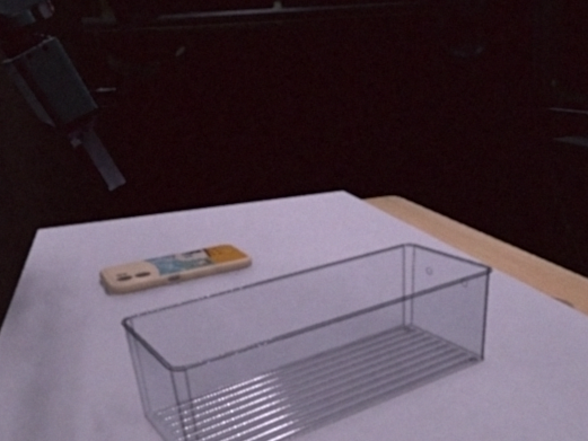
| the phone case @ x=187, y=271 z-depth | 29.4in |
| range to the spot at pixel x=66, y=84 | 24.6in |
| the clear plastic tray @ x=411, y=333 depth from viewpoint | 18.2in |
| the spot at pixel x=228, y=247 z distance from camera | 32.5in |
| the spot at pixel x=17, y=59 distance from lens | 23.7in |
| which nearer the spot at pixel x=8, y=5 or the spot at pixel x=55, y=64 | The spot at pixel x=8, y=5 |
| the spot at pixel x=81, y=95 depth (from camera) | 24.9in |
